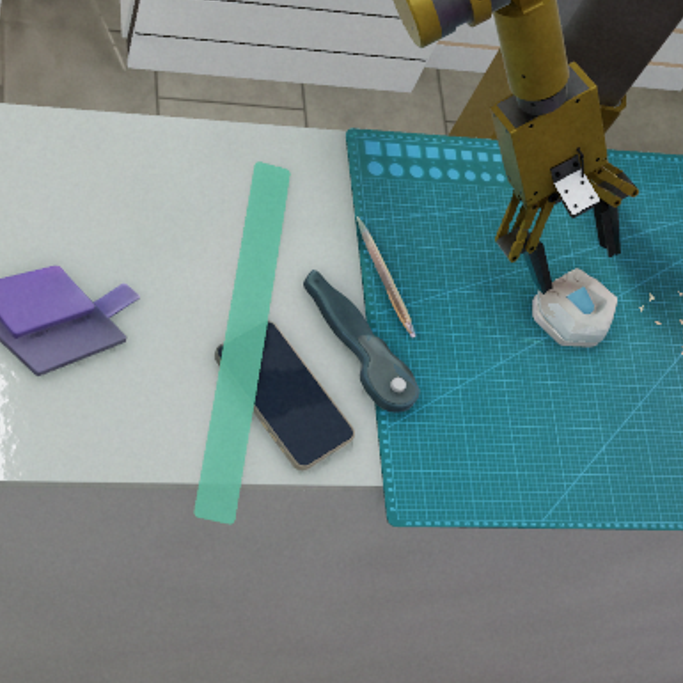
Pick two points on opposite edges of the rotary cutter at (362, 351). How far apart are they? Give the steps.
Physical size ~ 17.0 cm
Edges: (303, 282), (411, 407)
Size in pixels = sqrt((411 - 303)**2 + (407 - 282)**2) = 165 px
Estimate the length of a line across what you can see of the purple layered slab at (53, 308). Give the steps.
Physical size ~ 9.7 cm
Edges: (43, 267), (67, 365)
Size in pixels = sqrt((67 - 43)**2 + (365 - 267)**2) = 101 px
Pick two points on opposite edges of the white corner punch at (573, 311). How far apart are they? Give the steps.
Physical size ~ 7.5 cm
Edges: (550, 336), (601, 284)
Size in pixels = sqrt((601 - 550)**2 + (336 - 284)**2) = 73 px
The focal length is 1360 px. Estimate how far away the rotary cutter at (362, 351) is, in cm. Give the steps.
Depth = focal length * physical size / size in pixels = 1360 * 17.0 / 165 = 140.1 cm
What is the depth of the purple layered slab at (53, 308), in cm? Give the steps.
Depth = focal length * physical size / size in pixels = 1360 * 9.7 / 101 = 130.6 cm
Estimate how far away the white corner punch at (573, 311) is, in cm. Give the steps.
Depth = focal length * physical size / size in pixels = 1360 * 7.5 / 73 = 139.7 cm
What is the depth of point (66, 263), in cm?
132.2
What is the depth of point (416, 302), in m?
1.397
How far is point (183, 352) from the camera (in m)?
1.318
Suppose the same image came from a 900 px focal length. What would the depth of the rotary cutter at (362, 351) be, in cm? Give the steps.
Depth = focal length * physical size / size in pixels = 900 * 17.0 / 165 = 92.7 cm
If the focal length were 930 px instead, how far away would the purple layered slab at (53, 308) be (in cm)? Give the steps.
Depth = focal length * physical size / size in pixels = 930 * 9.7 / 101 = 89.3 cm
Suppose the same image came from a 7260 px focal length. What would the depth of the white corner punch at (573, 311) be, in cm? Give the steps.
Depth = focal length * physical size / size in pixels = 7260 * 7.5 / 73 = 745.9 cm
